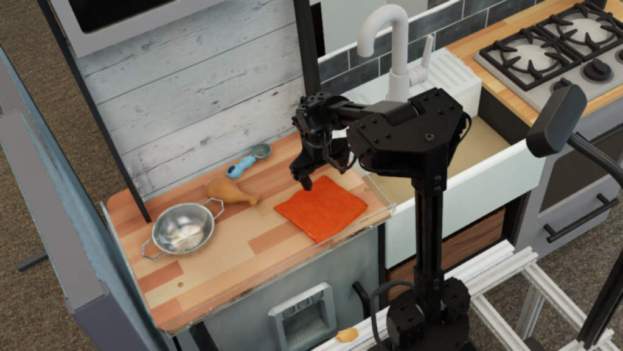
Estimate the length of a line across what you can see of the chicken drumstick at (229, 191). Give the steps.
Actual span ~ 9.0 cm
Endpoints: (206, 185), (259, 200)
Apparent span = sqrt((259 - 206)**2 + (200 - 185)**2) = 55 px
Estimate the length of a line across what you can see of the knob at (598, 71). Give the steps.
Actual span ~ 4.6 cm
Endpoints: (586, 64), (608, 77)
Apparent span = sqrt((608 - 586)**2 + (77 - 64)**2) = 26 px
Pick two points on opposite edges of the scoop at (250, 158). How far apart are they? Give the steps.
Actual span ~ 9.1 cm
Endpoints: (227, 174), (270, 145)
Apparent span = sqrt((270 - 227)**2 + (174 - 145)**2) = 52 px
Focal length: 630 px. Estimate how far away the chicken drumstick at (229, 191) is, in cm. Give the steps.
Distance from the camera = focal length * actual span / apparent span = 630 * 9.0 / 55 = 103.1 cm
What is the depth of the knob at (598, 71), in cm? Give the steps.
Distance from the camera = focal length * actual span / apparent span = 630 * 4.6 / 26 = 111.5 cm
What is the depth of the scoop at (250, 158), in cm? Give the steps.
Distance from the camera = focal length * actual span / apparent span = 630 * 9.1 / 52 = 110.2 cm
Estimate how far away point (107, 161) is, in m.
1.880
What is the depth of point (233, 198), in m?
1.033
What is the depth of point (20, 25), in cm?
237.9
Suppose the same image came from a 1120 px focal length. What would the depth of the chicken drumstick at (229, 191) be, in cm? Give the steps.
Distance from the camera = focal length * actual span / apparent span = 1120 * 9.0 / 55 = 183.3 cm
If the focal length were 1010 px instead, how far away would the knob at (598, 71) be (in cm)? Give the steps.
Distance from the camera = focal length * actual span / apparent span = 1010 * 4.6 / 26 = 178.7 cm
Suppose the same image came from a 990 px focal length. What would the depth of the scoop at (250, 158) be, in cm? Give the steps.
Distance from the camera = focal length * actual span / apparent span = 990 * 9.1 / 52 = 173.2 cm
